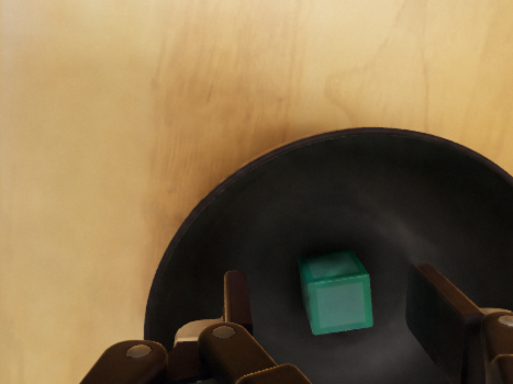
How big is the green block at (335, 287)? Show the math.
Real size ≈ 3.8 cm
Edges: (330, 253), (342, 331)
Size in pixels = sqrt((342 - 330)^2 + (331 - 253)^2) = 79 px
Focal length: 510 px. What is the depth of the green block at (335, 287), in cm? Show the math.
Depth = focal length * real size / size in pixels = 510 * 3.8 / 79 = 24.5 cm
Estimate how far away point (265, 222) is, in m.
0.25
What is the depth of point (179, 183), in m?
0.25
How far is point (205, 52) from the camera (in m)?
0.24
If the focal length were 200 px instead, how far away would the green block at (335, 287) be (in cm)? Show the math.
Depth = focal length * real size / size in pixels = 200 * 3.8 / 79 = 9.6 cm
